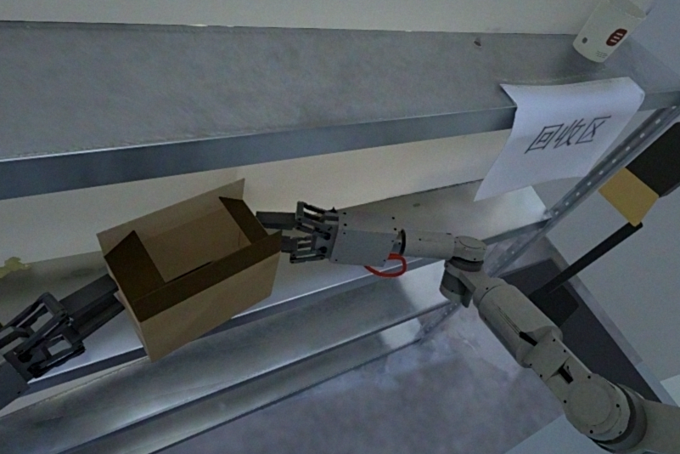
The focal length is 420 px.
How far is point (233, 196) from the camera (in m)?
0.60
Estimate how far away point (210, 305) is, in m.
0.57
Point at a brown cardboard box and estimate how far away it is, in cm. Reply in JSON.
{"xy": [210, 234], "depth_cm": 63.8}
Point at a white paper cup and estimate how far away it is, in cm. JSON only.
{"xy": [600, 34], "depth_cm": 65.6}
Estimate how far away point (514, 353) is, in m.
0.56
